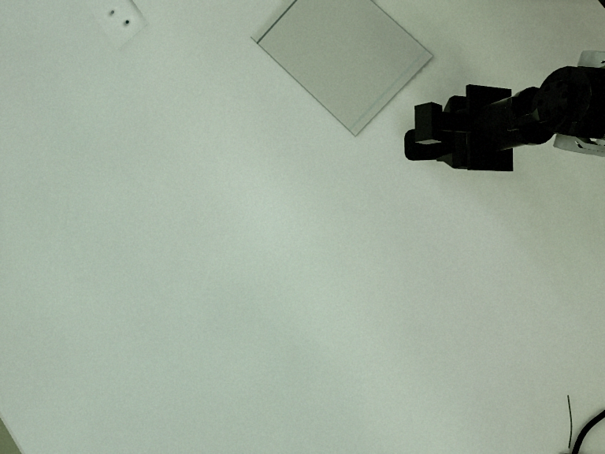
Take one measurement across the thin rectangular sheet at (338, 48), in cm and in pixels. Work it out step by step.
Physical size: about 17.3 cm
Endpoints: (302, 87), (379, 6)
Size in pixels = sqrt((379 - 302)^2 + (87 - 6)^2) = 112 px
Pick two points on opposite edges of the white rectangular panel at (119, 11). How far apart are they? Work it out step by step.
Physical size: about 7.1 cm
Endpoints: (100, 25), (134, 2)
Size in pixels = sqrt((134 - 100)^2 + (25 - 2)^2) = 41 px
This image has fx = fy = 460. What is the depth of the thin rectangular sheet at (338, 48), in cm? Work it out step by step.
Distance = focal length * physical size / size in pixels = 460 * 17.3 / 112 = 71.1 cm
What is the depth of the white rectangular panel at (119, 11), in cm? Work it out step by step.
Distance = focal length * physical size / size in pixels = 460 * 7.1 / 41 = 79.7 cm
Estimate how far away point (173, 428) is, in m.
0.77
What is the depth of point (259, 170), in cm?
74.9
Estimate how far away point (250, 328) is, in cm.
74.8
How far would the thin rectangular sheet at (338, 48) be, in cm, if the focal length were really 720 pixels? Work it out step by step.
Distance = focal length * physical size / size in pixels = 720 * 17.3 / 112 = 111.2 cm
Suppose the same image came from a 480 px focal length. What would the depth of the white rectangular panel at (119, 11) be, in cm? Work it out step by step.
Distance = focal length * physical size / size in pixels = 480 * 7.1 / 41 = 83.1 cm
